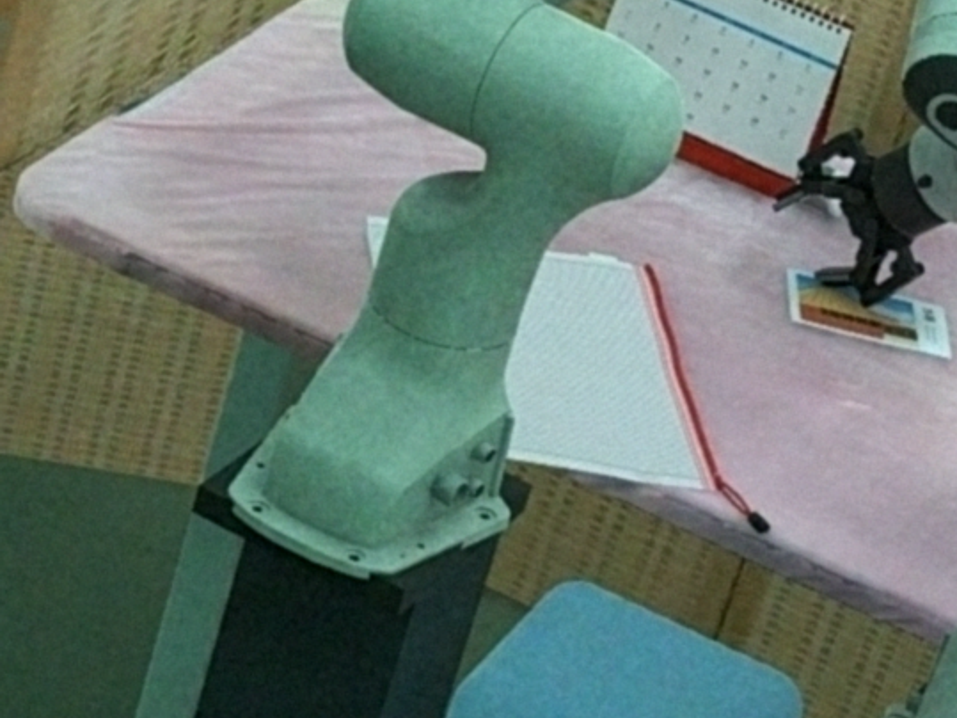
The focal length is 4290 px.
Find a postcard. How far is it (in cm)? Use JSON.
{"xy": [895, 319], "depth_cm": 363.8}
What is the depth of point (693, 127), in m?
3.761
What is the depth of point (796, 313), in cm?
359.0
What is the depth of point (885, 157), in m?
3.575
